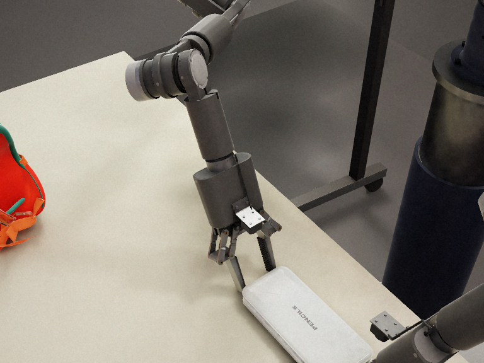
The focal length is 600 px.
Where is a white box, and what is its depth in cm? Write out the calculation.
Location: (328, 333)
Edge pixels: (284, 348), (326, 304)
Apparent size = √((326 − 284)² + (348 − 304)²) = 61 px
Physical size ≈ 9.0 cm
Depth = focal length × physical size / apparent size = 600 × 9.0 / 61 = 88.5 cm
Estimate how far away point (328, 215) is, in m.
2.107
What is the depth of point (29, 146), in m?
1.194
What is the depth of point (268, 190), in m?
1.095
